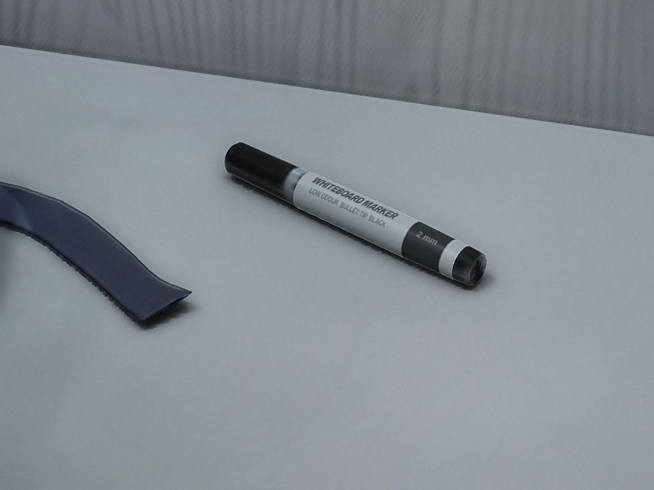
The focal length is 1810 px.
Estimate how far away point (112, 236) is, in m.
0.831
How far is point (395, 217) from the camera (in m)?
0.829
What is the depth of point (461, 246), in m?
0.812
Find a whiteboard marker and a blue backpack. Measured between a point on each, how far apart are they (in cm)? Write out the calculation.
Whiteboard marker: pixel (328, 196), depth ≈ 84.4 cm
Blue backpack: pixel (121, 273), depth ≈ 80.5 cm
Difference in the image plane ≈ 9.8 cm
Depth difference = 84.4 − 80.5 = 3.9 cm
Total distance = √(difference in the image plane² + depth difference²) = √(9.8² + 3.9²) = 10.5 cm
